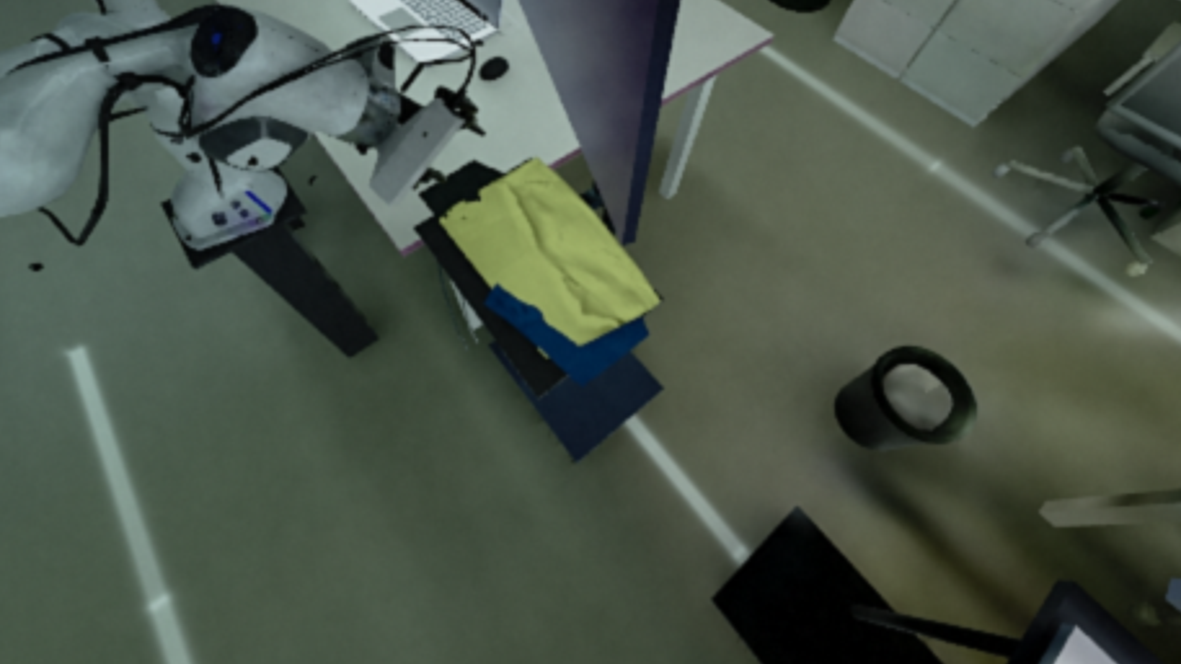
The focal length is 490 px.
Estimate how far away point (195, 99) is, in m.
0.480
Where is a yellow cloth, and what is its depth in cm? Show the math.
Pixel: (531, 244)
Opposite edges: (483, 304), (596, 214)
Apparent size = √((596 − 483)² + (304 − 214)²) = 144 px
Actual size ≈ 25.5 cm
Distance = focal length × actual size ÷ apparent size = 490 × 25.5 ÷ 144 = 86.8 cm
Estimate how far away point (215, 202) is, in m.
0.946
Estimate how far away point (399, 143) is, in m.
0.555
